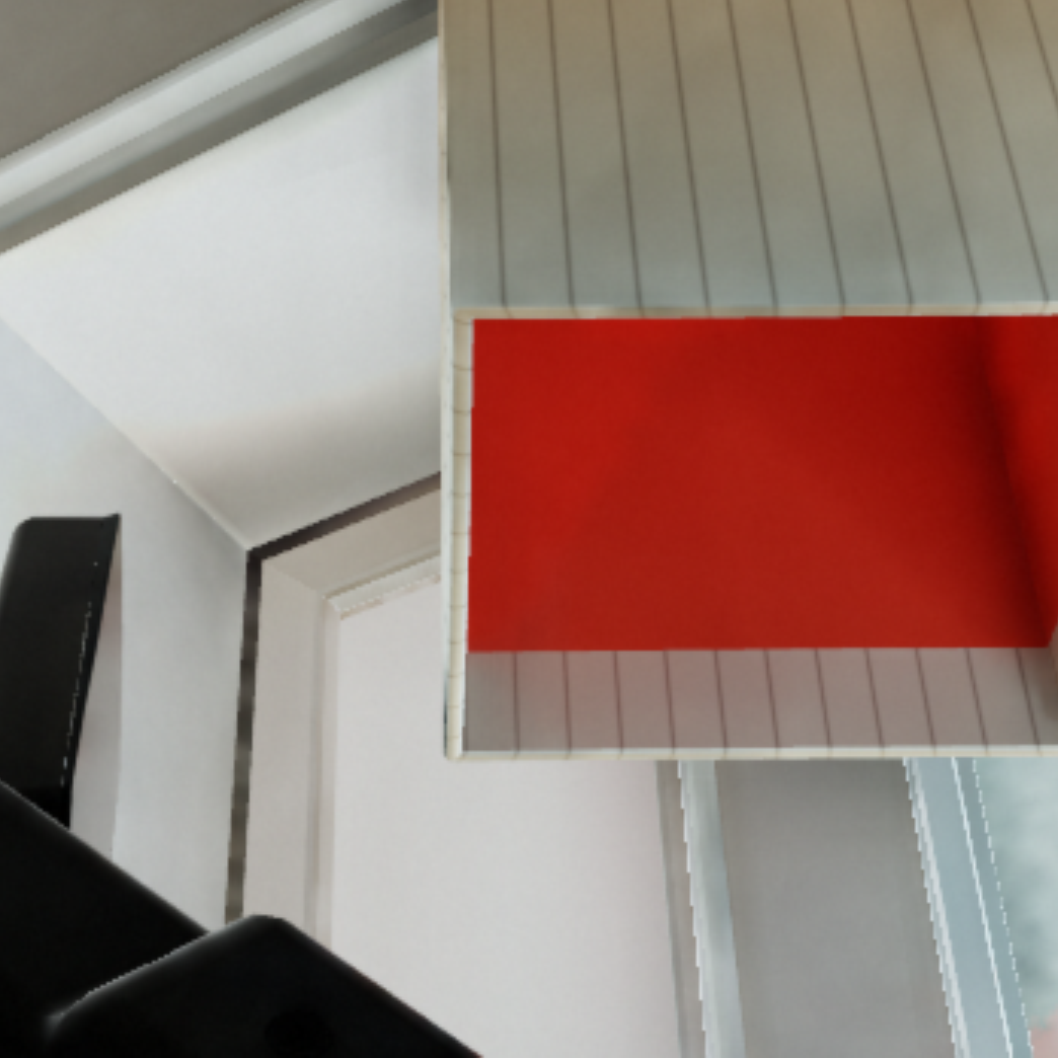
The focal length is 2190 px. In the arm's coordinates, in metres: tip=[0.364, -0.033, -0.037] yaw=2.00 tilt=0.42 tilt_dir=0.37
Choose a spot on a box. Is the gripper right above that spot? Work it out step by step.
Box: at (886, 238)
Spot straight below the gripper: (647, 317)
Offset right in the picture ≈ 0.021 m
Offset up in the picture ≈ 0.003 m
Picture right, in the arm's axes = (cos(yaw), sin(yaw)) = (cos(2.00), sin(2.00)) = (-0.416, 0.909)
Picture up, in the arm's axes = (-sin(yaw), cos(yaw)) = (-0.909, -0.416)
Move = offset right × picture right + offset up × picture up = 0.021 × (-0.416, 0.909) + 0.003 × (-0.909, -0.416) = (-0.011, 0.018) m
Goal = tip + move = (0.364, -0.033) + (-0.011, 0.018) = (0.353, -0.015) m
Length of the move = √((-0.011)² + 0.018²) = 0.021 m
Lined up (within 0.02 m)? 0.021 ≥ 0.02, so no
